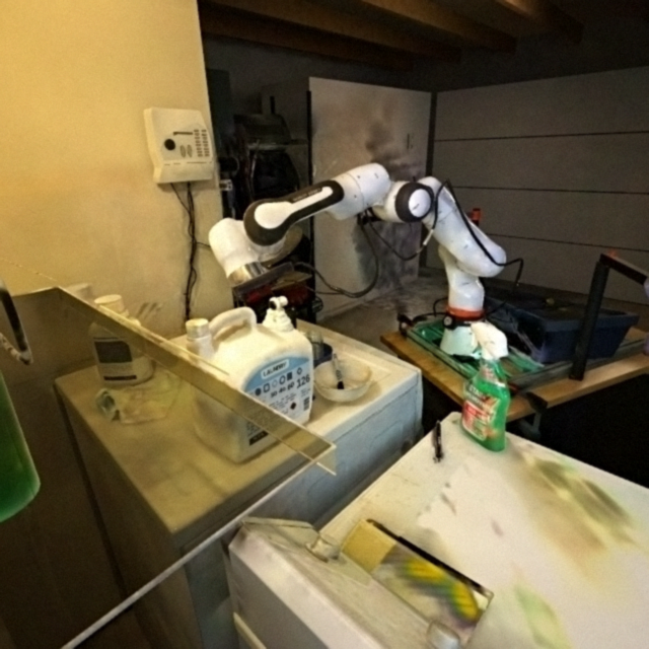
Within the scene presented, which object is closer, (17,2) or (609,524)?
(609,524)

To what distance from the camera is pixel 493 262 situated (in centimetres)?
118.8

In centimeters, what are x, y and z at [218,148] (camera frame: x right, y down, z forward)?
(-43.7, -72.5, 169.2)

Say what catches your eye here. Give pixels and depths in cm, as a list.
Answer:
- green spray bottle (486, 409): 85.8 cm

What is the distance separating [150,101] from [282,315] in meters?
0.829

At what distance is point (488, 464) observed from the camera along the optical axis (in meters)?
0.840

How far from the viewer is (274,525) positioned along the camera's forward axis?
579 mm

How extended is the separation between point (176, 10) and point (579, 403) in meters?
1.742

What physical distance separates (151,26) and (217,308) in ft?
2.800

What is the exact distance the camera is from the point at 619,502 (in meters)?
0.741

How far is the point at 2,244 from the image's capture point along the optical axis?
1.010 m

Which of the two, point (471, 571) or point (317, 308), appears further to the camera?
point (317, 308)

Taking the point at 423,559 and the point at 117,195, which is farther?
the point at 117,195

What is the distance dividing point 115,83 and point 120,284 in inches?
21.47

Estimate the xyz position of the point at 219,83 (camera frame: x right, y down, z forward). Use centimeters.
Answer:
(-51.4, -118.0, 201.1)

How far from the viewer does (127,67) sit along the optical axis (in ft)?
3.656

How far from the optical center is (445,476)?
0.815 metres

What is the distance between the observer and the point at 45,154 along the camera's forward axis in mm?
1029
